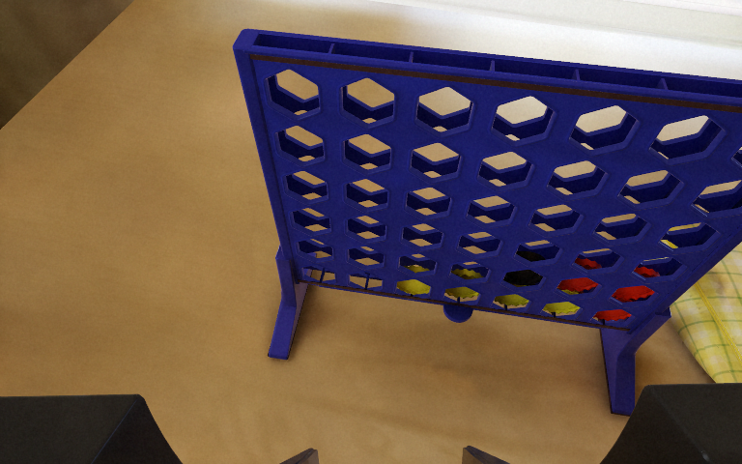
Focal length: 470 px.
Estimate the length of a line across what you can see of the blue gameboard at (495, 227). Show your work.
True size ~ 25.7 cm
Endpoints: (270, 204), (729, 252)
Apparent size = sqrt((729 - 270)**2 + (252 - 204)**2) = 462 px
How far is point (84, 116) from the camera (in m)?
0.537
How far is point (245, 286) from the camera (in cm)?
41.0
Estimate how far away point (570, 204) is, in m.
0.244
